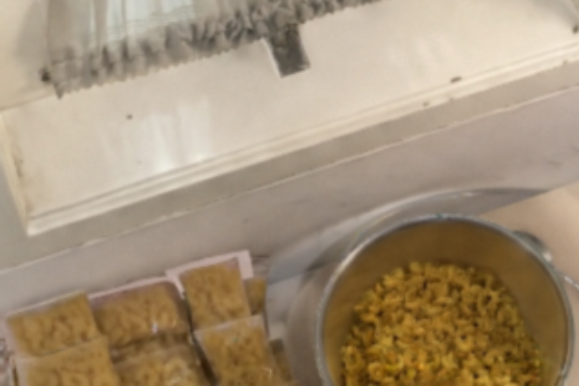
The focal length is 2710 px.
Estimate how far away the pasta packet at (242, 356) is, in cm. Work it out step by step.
Actual size ≈ 4.9 cm
Edge pixels: (211, 366), (271, 348)
Size in pixels = √((271 - 211)² + (366 - 348)²) = 63 px
Depth = focal length · actual size / size in pixels = 2710 · 4.9 / 63 = 210.8 cm
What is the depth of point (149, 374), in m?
2.154
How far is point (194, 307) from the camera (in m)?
2.180
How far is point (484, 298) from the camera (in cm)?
227.1
